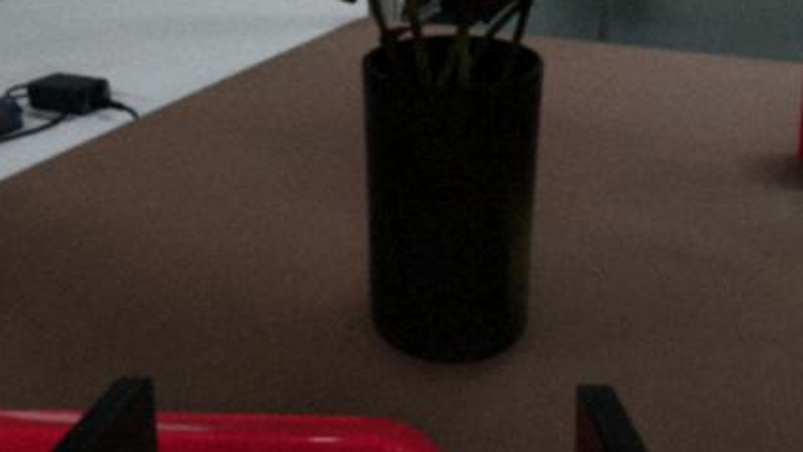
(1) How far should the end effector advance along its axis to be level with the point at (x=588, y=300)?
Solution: 28.5 cm
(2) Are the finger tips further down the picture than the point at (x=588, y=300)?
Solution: yes
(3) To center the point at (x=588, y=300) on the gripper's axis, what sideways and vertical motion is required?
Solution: 11.3 cm right; 7.9 cm down
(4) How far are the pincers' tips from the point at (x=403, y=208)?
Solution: 20.5 cm
